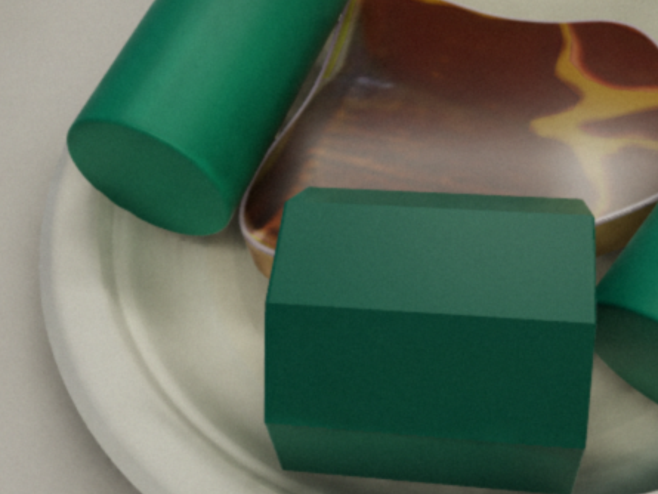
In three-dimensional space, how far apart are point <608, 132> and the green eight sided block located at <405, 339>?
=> Around 7 centimeters, point to point.
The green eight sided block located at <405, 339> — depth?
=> The camera is 12 centimeters from the green eight sided block located at <405, 339>.
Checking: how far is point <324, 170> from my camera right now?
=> 17 centimeters or so.
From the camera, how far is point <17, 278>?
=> 18 centimeters.
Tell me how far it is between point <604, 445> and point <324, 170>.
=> roughly 6 centimeters
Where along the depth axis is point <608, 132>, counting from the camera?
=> Depth: 16 centimeters.
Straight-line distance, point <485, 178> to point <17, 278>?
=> Roughly 9 centimeters in a straight line.
